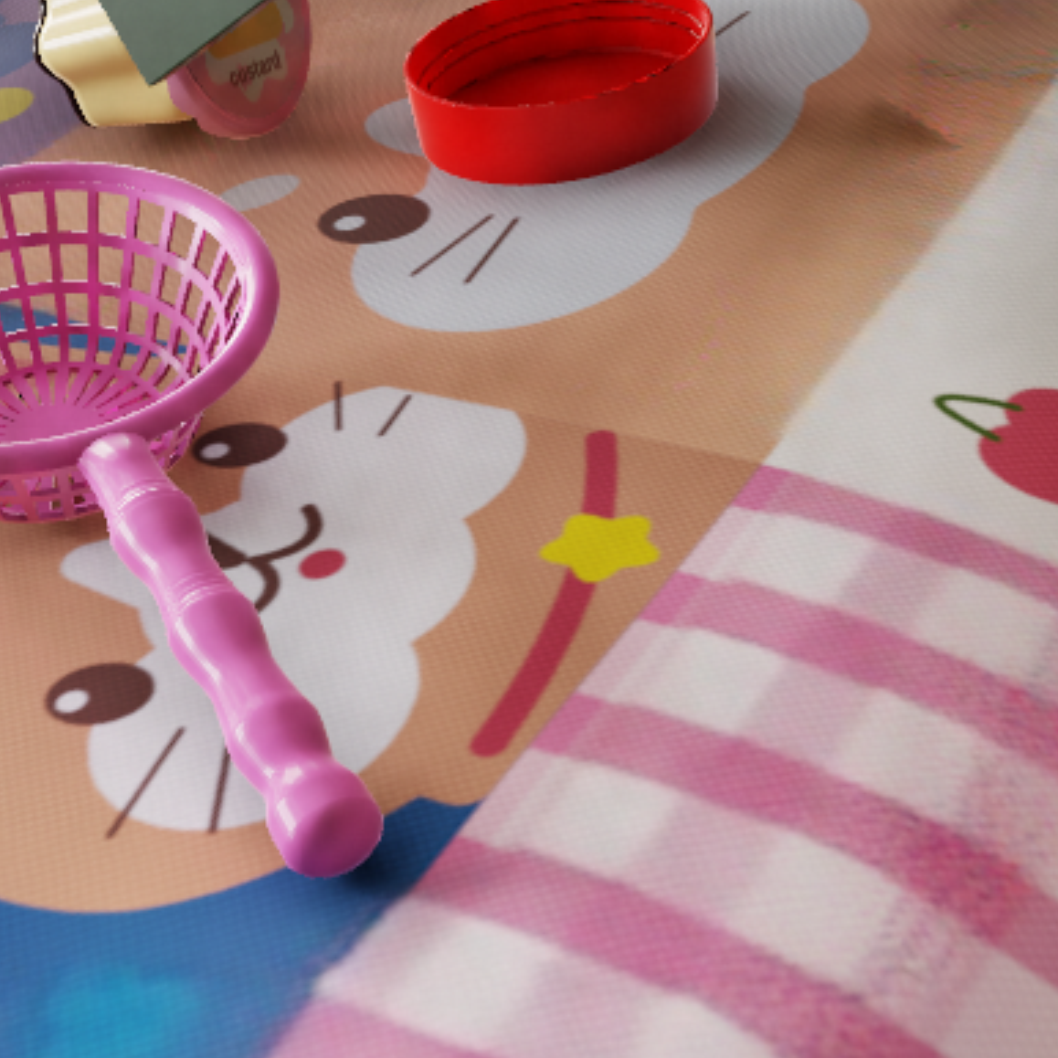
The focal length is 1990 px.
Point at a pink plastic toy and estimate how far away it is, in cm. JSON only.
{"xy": [305, 790], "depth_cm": 24.3}
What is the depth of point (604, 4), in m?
0.437
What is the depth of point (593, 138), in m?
0.392
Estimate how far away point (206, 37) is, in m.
0.380
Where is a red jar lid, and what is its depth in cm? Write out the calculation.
Location: (494, 72)
Endpoints: (414, 112), (714, 52)
Size in the image = √((714 - 414)² + (112 - 52)²) = 306 px
True size ≈ 6.2 cm
Distance = focal length · true size / size in the image = 1990 · 6.2 / 306 = 40.3 cm
